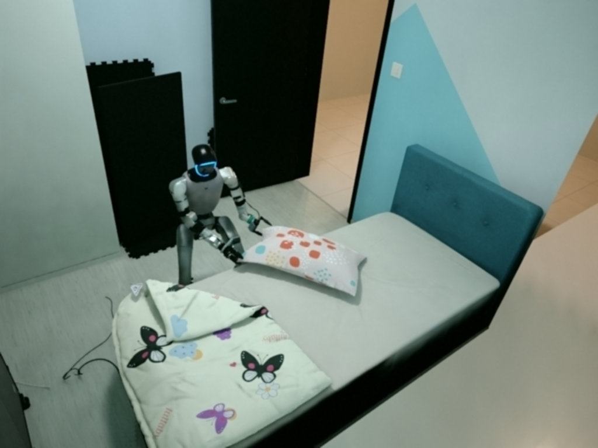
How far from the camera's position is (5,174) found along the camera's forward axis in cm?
234.2

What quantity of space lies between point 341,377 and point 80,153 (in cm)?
194.8

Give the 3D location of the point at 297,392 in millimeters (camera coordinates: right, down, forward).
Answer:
(-6, 666, 1689)

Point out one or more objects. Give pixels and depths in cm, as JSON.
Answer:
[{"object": "pink pillow", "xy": [331, 261], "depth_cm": 226.1}, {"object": "cream blanket", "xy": [220, 373], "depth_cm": 175.9}]

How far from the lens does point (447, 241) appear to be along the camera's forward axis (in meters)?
2.748

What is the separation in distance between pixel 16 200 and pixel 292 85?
2.189 metres

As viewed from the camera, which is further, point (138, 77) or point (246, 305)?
point (138, 77)

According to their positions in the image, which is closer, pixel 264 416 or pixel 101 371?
pixel 264 416

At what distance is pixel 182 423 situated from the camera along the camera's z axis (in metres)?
1.575

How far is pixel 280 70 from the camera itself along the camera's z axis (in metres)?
3.441

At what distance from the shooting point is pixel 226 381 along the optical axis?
5.665 feet

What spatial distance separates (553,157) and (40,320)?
2.989m

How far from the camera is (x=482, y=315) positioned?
8.570 feet

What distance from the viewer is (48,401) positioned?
213.0 centimetres

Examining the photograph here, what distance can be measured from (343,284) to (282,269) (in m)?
0.347

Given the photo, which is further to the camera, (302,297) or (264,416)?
(302,297)

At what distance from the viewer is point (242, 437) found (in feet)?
5.101

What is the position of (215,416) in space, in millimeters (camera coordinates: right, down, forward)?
(-309, 714, 1587)
